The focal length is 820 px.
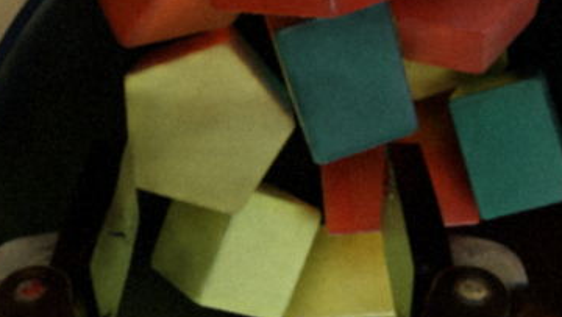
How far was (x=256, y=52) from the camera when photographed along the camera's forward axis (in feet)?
0.74

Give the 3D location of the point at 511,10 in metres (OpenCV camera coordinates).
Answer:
(0.050, -0.032, 0.177)

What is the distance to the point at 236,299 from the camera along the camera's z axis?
0.732 ft

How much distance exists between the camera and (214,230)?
219 millimetres

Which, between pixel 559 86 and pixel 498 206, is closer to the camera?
pixel 498 206

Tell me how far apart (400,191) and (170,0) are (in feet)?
0.22

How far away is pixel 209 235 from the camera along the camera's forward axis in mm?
220

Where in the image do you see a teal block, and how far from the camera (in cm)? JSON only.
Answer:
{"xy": [514, 147], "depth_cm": 20.5}

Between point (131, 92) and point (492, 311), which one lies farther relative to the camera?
point (131, 92)

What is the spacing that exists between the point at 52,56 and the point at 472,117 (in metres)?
0.10

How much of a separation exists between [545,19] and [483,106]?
3.6 centimetres

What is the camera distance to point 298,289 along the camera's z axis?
23.9cm

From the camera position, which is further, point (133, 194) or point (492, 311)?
point (133, 194)

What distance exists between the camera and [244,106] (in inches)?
7.29

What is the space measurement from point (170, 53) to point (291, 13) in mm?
48

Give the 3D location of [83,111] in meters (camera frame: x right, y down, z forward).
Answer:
(-0.053, -0.013, 0.219)

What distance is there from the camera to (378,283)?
240mm

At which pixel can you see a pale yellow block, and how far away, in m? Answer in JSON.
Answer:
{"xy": [263, 280], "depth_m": 0.226}

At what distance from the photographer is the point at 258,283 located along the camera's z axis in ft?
0.74
